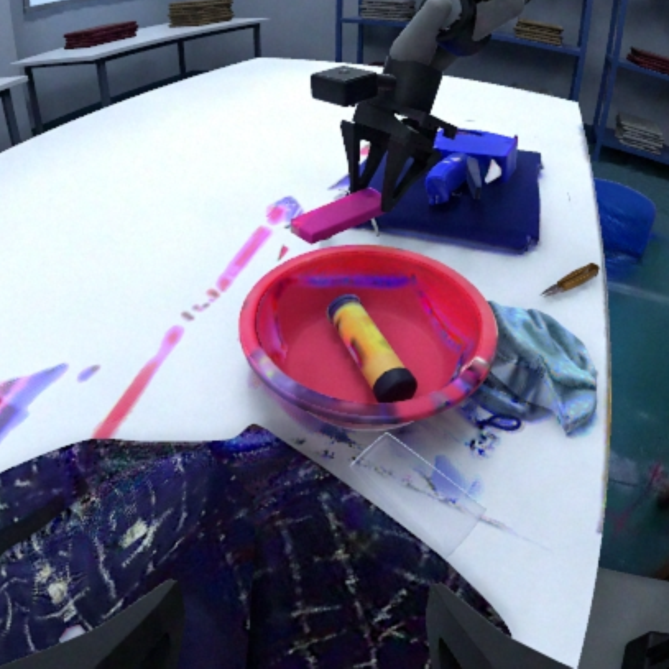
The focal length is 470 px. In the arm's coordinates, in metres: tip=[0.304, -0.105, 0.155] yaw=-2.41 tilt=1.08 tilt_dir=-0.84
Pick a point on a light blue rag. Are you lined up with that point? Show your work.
Light blue rag: pixel (566, 380)
Going straight down, the gripper lands at: (310, 662)
Error right in the image ~ 0.186 m
Error up in the image ~ 0.177 m
Image right, in the arm's axes = (cos(yaw), sin(yaw)) = (cos(-2.41), sin(-2.41)) = (-0.744, -0.668)
Image up, in the arm's axes = (-sin(yaw), cos(yaw)) = (0.668, -0.744)
Move = error right * image right + error up * image up = 0.186 * (-0.744, -0.668) + 0.177 * (0.668, -0.744) = (-0.020, -0.256) m
New position = tip + move = (0.304, -0.105) + (-0.020, -0.256) = (0.284, -0.361) m
Length of the move = sqrt((-0.020)**2 + (-0.256)**2) = 0.257 m
Lined up (within 0.02 m)? 0.257 >= 0.02, so no
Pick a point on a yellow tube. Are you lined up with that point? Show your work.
Yellow tube: pixel (354, 316)
Going straight down, the gripper lands at: (310, 662)
Error right in the image ~ 0.029 m
Error up in the image ~ 0.240 m
Image right, in the arm's axes = (cos(yaw), sin(yaw)) = (cos(-2.41), sin(-2.41)) = (-0.744, -0.668)
Image up, in the arm's axes = (-sin(yaw), cos(yaw)) = (0.668, -0.744)
Move = error right * image right + error up * image up = 0.029 * (-0.744, -0.668) + 0.240 * (0.668, -0.744) = (0.139, -0.198) m
New position = tip + move = (0.304, -0.105) + (0.139, -0.198) = (0.443, -0.303) m
Length of the move = sqrt(0.139**2 + (-0.198)**2) = 0.242 m
Lined up (within 0.02 m)? 0.242 >= 0.02, so no
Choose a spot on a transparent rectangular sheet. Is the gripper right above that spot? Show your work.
Transparent rectangular sheet: pixel (398, 469)
Going straight down, the gripper lands at: (310, 662)
Error right in the image ~ 0.052 m
Error up in the image ~ 0.121 m
Image right, in the arm's axes = (cos(yaw), sin(yaw)) = (cos(-2.41), sin(-2.41)) = (-0.744, -0.668)
Image up, in the arm's axes = (-sin(yaw), cos(yaw)) = (0.668, -0.744)
Move = error right * image right + error up * image up = 0.052 * (-0.744, -0.668) + 0.121 * (0.668, -0.744) = (0.042, -0.125) m
New position = tip + move = (0.304, -0.105) + (0.042, -0.125) = (0.346, -0.230) m
Length of the move = sqrt(0.042**2 + (-0.125)**2) = 0.132 m
Lined up (within 0.02 m)? 0.132 >= 0.02, so no
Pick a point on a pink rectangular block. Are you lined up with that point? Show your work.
Pink rectangular block: pixel (306, 227)
Going straight down, the gripper lands at: (310, 662)
Error right in the image ~ -0.010 m
Error up in the image ~ 0.326 m
Image right, in the arm's axes = (cos(yaw), sin(yaw)) = (cos(-2.41), sin(-2.41)) = (-0.744, -0.668)
Image up, in the arm's axes = (-sin(yaw), cos(yaw)) = (0.668, -0.744)
Move = error right * image right + error up * image up = -0.010 * (-0.744, -0.668) + 0.326 * (0.668, -0.744) = (0.225, -0.236) m
New position = tip + move = (0.304, -0.105) + (0.225, -0.236) = (0.529, -0.341) m
Length of the move = sqrt(0.225**2 + (-0.236)**2) = 0.326 m
Lined up (within 0.02 m)? 0.326 >= 0.02, so no
